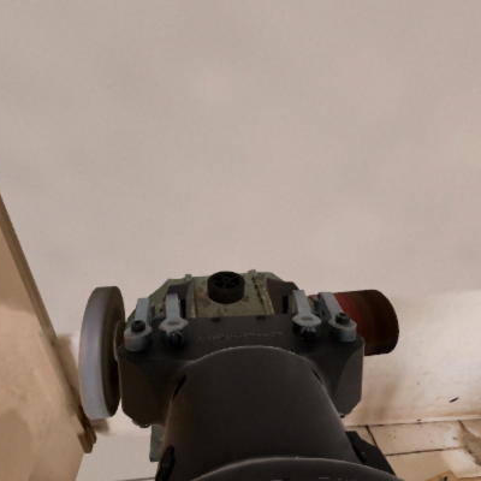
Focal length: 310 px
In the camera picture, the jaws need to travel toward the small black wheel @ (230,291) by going down.
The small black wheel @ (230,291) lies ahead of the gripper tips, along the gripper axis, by 3.1 inches.
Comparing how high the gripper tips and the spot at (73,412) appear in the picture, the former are higher.
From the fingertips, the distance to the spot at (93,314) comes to 6.1 inches.
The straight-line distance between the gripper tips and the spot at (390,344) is 9.5 inches.
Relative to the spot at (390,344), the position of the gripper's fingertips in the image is higher.
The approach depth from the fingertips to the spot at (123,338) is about 3.6 inches.
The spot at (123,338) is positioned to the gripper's left.
